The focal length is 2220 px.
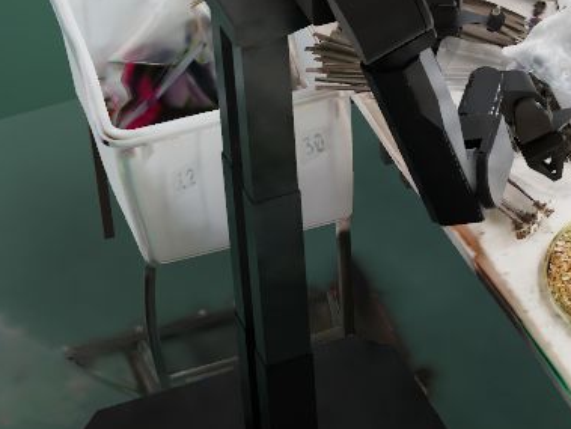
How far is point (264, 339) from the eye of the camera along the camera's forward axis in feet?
11.222

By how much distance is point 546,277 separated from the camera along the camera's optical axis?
334.2 cm

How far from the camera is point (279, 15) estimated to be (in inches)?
120.24

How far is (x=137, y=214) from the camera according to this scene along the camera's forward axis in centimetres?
394.2

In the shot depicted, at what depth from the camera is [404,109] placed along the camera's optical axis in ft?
9.914

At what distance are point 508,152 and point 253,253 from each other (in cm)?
40.7

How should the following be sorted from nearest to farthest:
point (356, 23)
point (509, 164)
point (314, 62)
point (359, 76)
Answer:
point (356, 23)
point (509, 164)
point (359, 76)
point (314, 62)

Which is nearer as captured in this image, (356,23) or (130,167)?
(356,23)

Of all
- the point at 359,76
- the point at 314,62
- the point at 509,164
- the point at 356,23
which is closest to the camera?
the point at 356,23

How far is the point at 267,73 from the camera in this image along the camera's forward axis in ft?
10.232

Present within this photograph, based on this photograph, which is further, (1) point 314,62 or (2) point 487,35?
(1) point 314,62

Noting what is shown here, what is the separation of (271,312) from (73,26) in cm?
87.9

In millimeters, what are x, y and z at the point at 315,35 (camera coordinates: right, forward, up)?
(52, 3875, 312)

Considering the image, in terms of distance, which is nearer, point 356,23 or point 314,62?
point 356,23

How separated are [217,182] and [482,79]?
28.63 inches

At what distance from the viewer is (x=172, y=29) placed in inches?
170.46

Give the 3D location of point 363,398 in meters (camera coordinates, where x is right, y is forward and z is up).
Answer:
(0.137, 3.889, -0.321)

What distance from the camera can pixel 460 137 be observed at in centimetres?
311.0

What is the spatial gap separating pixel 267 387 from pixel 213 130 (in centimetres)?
57.2

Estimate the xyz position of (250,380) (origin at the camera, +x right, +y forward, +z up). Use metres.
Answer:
(-0.056, 3.594, -0.268)

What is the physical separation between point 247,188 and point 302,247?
0.455ft

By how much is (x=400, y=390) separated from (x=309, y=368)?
44.6 cm

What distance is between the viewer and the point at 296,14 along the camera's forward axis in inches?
120.57
